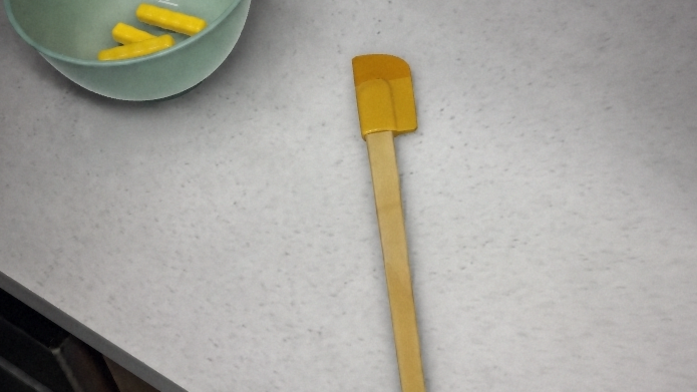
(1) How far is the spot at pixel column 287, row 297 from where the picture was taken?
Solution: around 92.9cm
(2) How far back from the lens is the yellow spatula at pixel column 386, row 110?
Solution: around 99.6cm
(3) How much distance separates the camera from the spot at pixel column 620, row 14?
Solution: around 102.9cm
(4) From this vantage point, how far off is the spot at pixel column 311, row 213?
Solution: around 96.5cm
